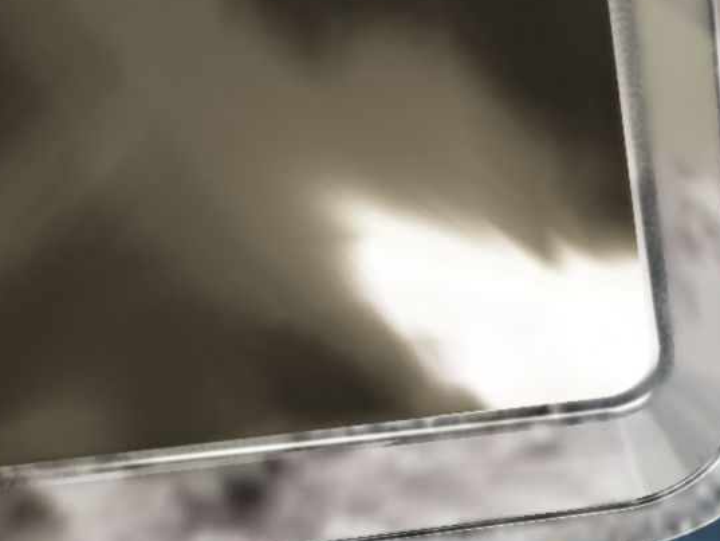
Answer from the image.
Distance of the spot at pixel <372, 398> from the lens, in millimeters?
Roughly 223 millimeters
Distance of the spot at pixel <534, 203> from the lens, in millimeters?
Roughly 203 millimeters
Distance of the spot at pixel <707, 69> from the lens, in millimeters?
Roughly 177 millimeters
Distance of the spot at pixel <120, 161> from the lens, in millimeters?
Roughly 206 millimeters
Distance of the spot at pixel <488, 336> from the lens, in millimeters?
Roughly 215 millimeters
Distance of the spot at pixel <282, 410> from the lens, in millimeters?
Roughly 225 millimeters
